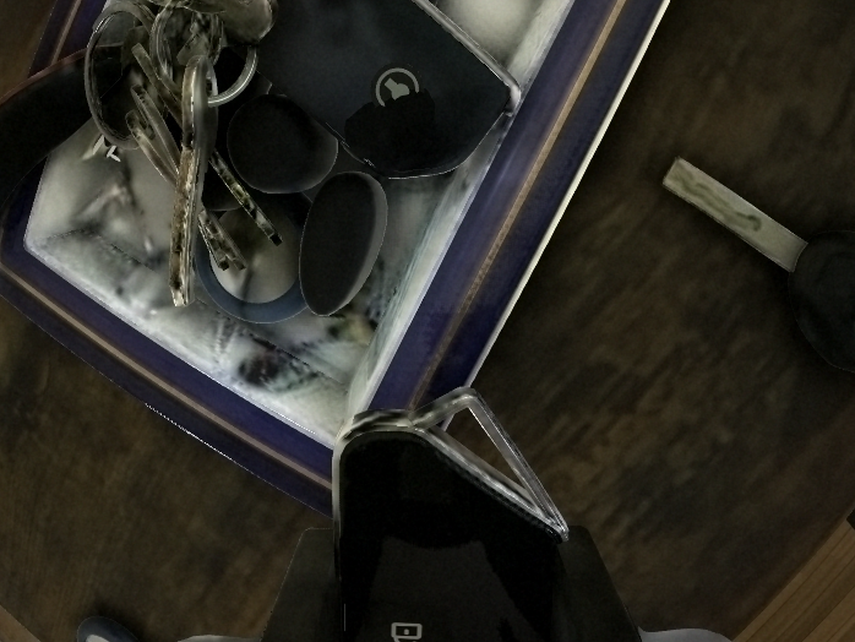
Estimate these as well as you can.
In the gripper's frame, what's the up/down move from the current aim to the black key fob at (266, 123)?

up: 7.8 cm

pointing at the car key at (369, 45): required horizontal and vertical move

left: 1.5 cm, up: 9.3 cm

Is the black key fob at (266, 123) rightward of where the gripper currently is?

no

